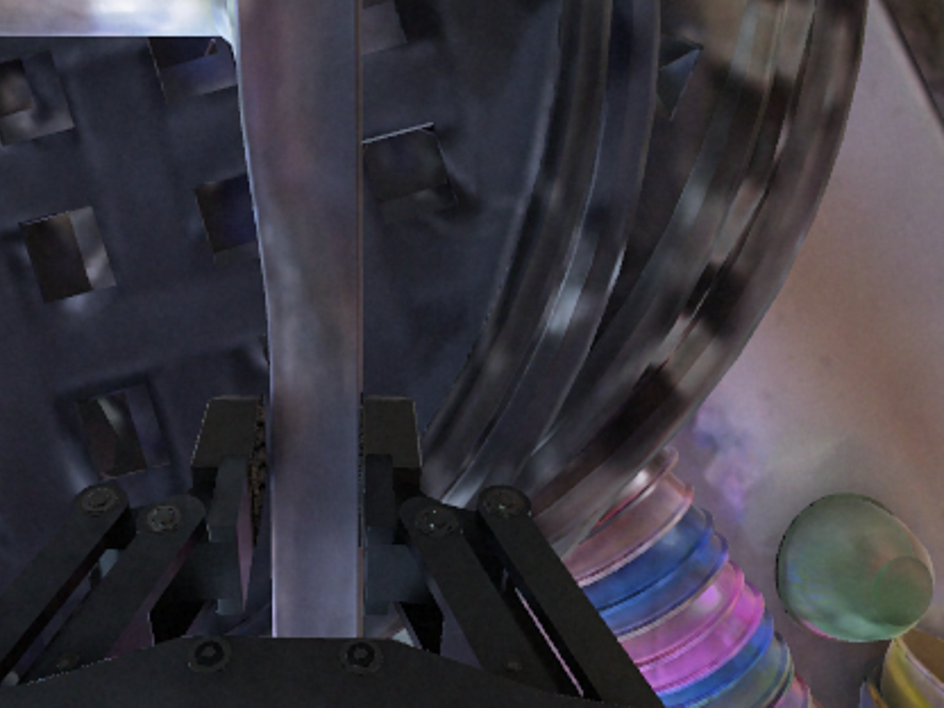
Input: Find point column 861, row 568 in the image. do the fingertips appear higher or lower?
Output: higher
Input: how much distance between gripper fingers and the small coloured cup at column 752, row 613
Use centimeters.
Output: around 20.5 cm
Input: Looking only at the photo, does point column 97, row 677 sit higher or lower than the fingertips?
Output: lower
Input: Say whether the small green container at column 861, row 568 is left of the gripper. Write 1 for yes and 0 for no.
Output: 0
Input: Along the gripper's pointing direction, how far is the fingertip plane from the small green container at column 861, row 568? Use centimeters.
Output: around 10.4 cm
